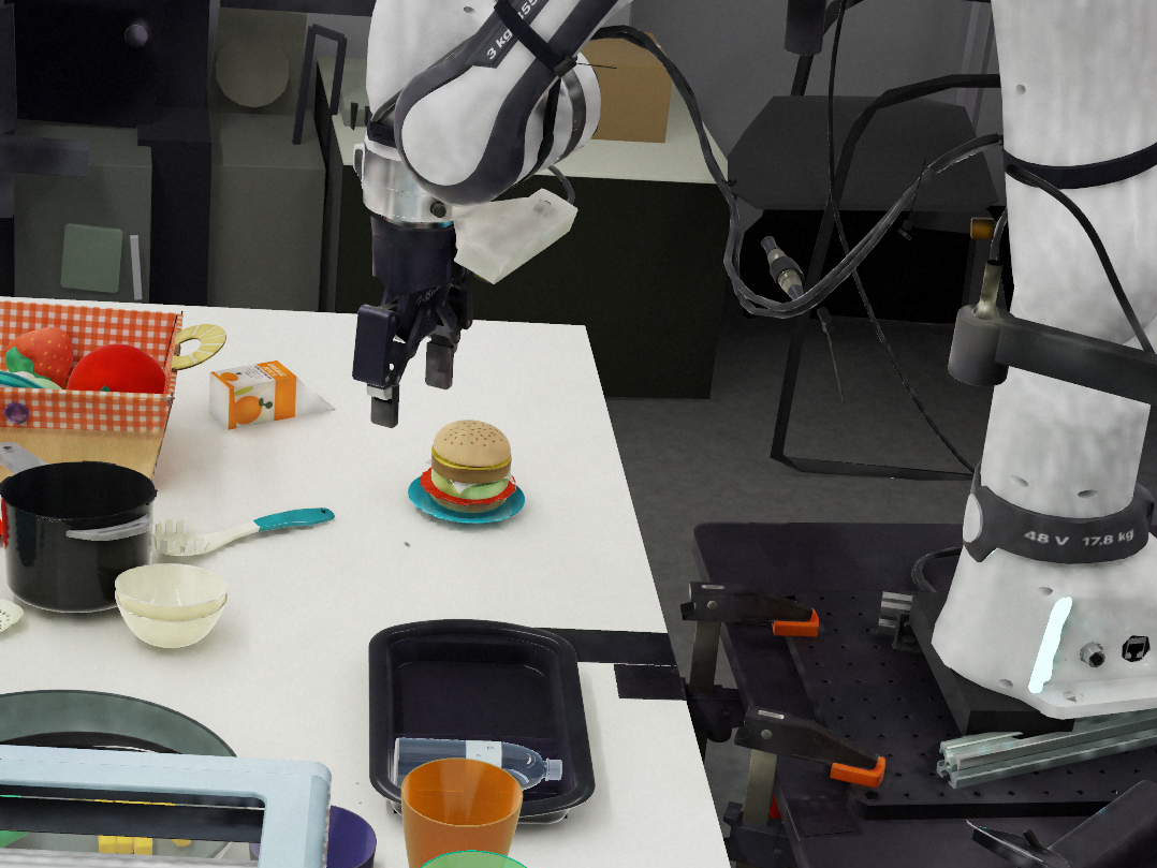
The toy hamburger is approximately 0.08 metres in width.
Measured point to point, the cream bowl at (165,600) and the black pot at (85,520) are 0.09 metres apart.
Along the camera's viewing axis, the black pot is 1.84 metres out.
